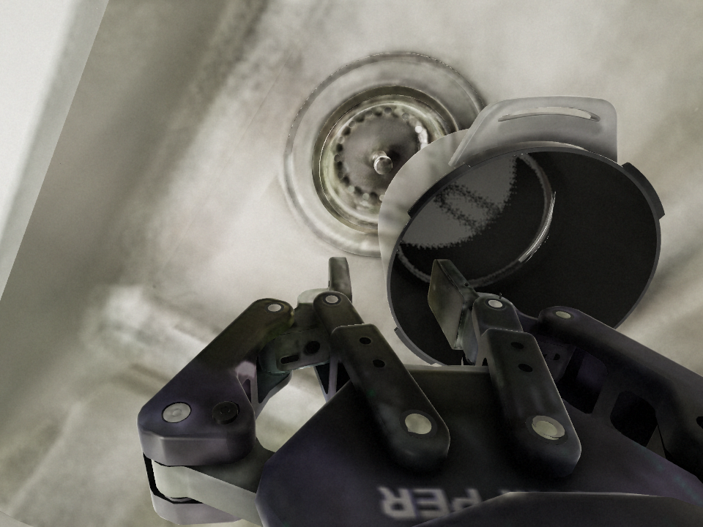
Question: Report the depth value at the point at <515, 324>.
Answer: approx. 12.2 centimeters

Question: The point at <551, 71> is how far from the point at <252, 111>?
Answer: approx. 15.5 centimeters

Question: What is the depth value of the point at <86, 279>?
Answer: approx. 21.9 centimeters

